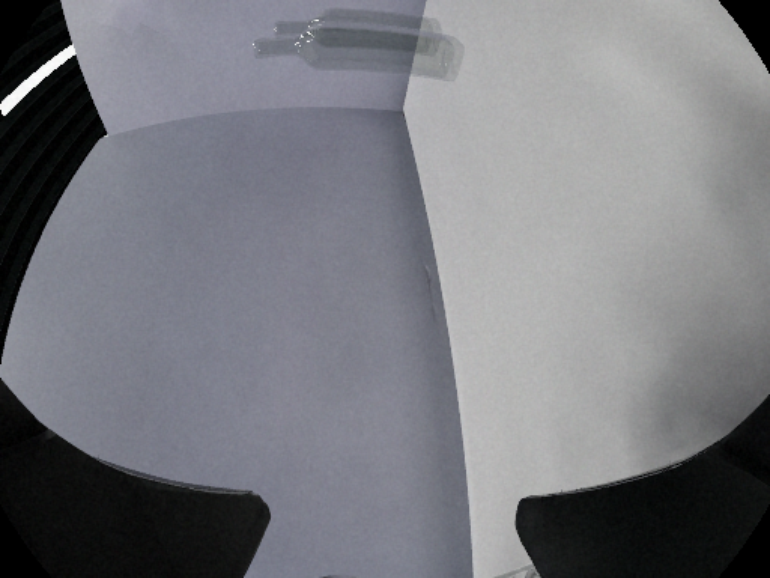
Query: Q: how far are the fingertips from the clear unlabeled bottle at (342, 39), in centimetres? Number only.
Result: 39.1
Query: how far forward must the claw go to be level with the spot at (460, 95)
Answer in centimetres. Number only.
Result: 25.7
Query: What is the two-direction offset between the gripper axis and the spot at (460, 95), in centimetres? Number only. Count right and down as positive.
Result: (9.1, -28.1)
Query: Check whether the spot at (475, 440) sits less than 16 cm away from the jaw tips.
Result: Nope
Query: For alignment with the spot at (536, 440), is a left correction of the hand required?
Result: Nope
